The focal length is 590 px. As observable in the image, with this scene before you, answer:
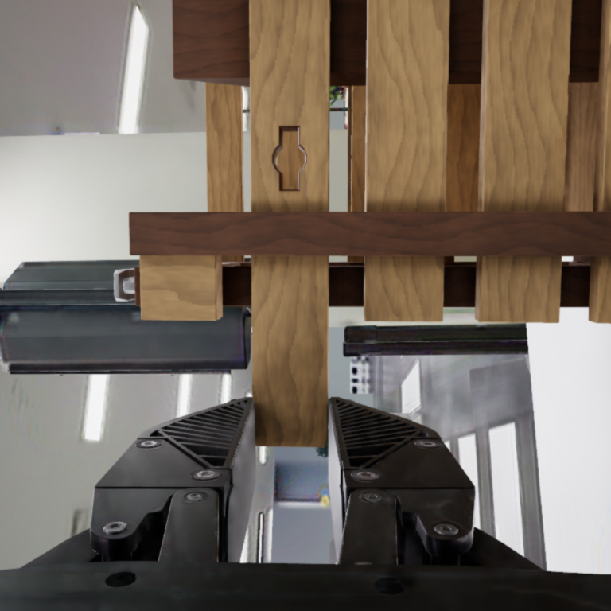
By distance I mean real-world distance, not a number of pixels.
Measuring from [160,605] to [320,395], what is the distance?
12.4 cm

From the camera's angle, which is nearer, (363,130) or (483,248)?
(483,248)

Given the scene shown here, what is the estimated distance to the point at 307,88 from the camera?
6.39 inches

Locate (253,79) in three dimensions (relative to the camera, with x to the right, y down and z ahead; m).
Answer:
(-0.014, -0.062, 0.163)

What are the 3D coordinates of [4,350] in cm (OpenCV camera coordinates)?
(-86.4, 12.9, 170.0)

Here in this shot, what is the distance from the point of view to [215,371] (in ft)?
5.59

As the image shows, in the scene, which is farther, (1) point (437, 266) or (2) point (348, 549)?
(1) point (437, 266)

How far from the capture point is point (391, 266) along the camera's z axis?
16.6 centimetres

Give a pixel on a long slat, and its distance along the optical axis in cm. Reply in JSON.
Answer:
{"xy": [286, 90], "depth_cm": 16.3}

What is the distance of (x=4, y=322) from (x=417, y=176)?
1.77 meters

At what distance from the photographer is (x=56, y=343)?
168.7 cm

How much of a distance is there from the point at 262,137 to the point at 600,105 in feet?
0.31

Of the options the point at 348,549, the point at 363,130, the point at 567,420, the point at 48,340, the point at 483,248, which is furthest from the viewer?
the point at 48,340

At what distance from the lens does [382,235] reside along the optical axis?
161 mm

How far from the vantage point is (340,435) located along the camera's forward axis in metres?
0.14

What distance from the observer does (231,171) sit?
10.58 inches

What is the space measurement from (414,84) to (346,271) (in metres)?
0.06

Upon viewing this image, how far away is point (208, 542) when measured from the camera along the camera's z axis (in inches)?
3.34
